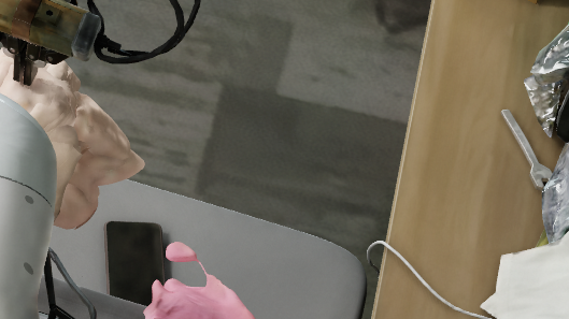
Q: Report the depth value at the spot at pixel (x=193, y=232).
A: about 3.23 metres
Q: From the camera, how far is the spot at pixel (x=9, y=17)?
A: about 2.08 metres
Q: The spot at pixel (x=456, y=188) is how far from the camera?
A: about 3.14 metres
